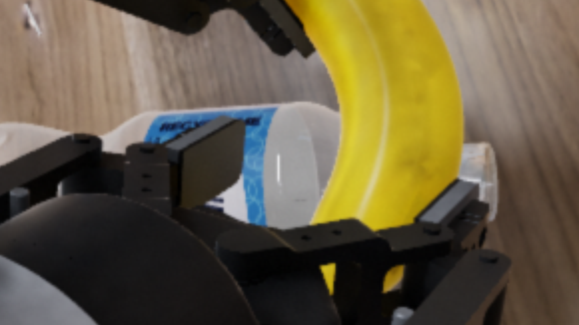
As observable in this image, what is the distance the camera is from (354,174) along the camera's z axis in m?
0.382

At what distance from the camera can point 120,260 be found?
0.815 ft

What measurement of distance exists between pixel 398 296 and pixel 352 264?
2.5 cm

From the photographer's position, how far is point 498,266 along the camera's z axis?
312 mm

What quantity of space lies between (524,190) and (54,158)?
21.6 cm

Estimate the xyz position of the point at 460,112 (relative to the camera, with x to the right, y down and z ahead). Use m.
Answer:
(0.053, -0.015, 0.390)

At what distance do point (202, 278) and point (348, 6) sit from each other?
0.535 ft

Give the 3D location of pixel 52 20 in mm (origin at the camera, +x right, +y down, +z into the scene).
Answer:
(-110, -66, 592)

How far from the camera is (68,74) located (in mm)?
581

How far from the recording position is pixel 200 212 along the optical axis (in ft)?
1.079

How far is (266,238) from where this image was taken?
29.9 centimetres

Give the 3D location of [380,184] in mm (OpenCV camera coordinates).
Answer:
(27, 7, 377)

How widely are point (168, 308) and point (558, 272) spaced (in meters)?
0.270

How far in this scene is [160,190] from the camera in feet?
1.066

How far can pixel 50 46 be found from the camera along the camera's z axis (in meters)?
0.589

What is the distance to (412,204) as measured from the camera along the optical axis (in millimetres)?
377
